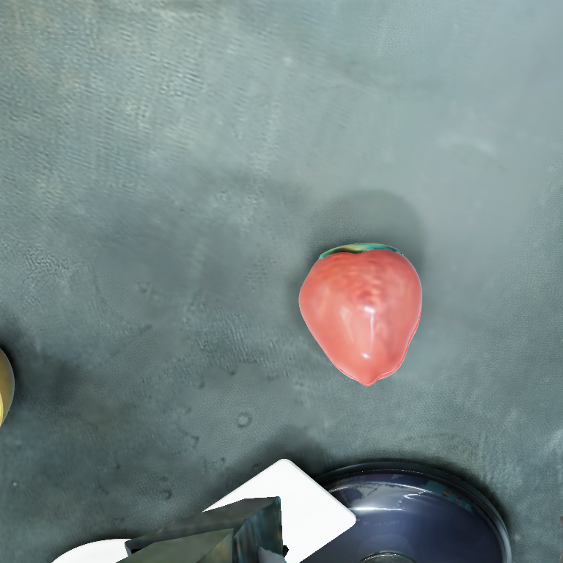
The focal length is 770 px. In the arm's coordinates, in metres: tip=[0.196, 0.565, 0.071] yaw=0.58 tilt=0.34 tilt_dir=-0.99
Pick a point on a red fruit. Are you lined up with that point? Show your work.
Red fruit: at (357, 283)
Where the gripper would land: (396, 218)
Error right in the picture ≈ -0.014 m
Error up in the picture ≈ -0.007 m
Picture right, in the arm's axes = (cos(yaw), sin(yaw)) = (cos(0.58), sin(0.58)) = (0.836, 0.548)
Picture up, in the arm's axes = (-sin(yaw), cos(yaw)) = (-0.548, 0.836)
Move = error right × picture right + error up × picture up = -0.014 × (0.836, 0.548) + (-0.007) × (-0.548, 0.836) = (-0.008, -0.014) m
Goal = tip + move = (0.196, 0.565) + (-0.008, -0.014) = (0.188, 0.551) m
Length of the move = √((-0.008)² + (-0.014)²) = 0.016 m
Lined up (within 0.02 m)? 0.016 < 0.02, so yes
